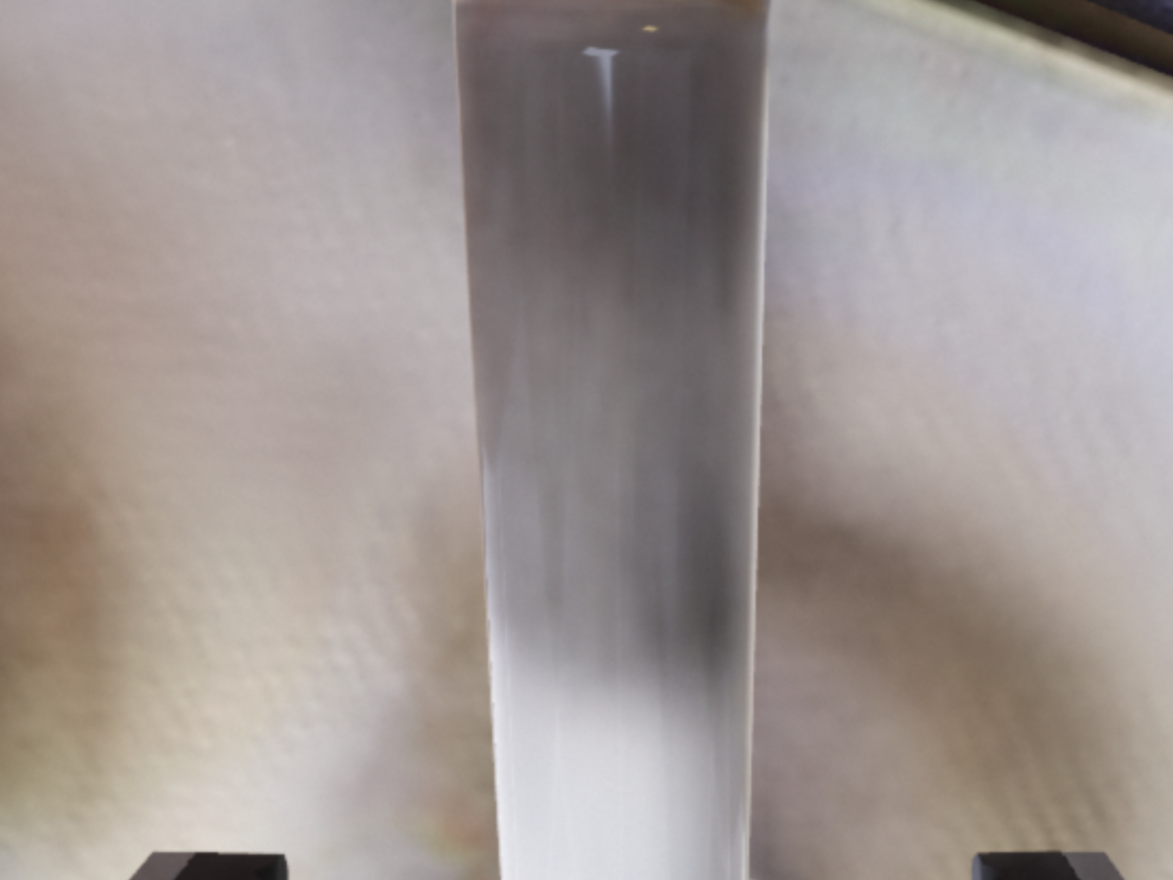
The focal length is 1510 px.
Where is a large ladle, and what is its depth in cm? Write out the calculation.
Location: (666, 431)
Edge pixels: (479, 486), (757, 486)
Span in pixels = 757 - 479 = 278 px
Actual span ~ 3.4 cm
Depth = focal length * actual span / span in pixels = 1510 * 3.4 / 278 = 18.5 cm
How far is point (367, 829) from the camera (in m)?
0.347
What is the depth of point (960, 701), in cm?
34.2
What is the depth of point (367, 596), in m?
0.338
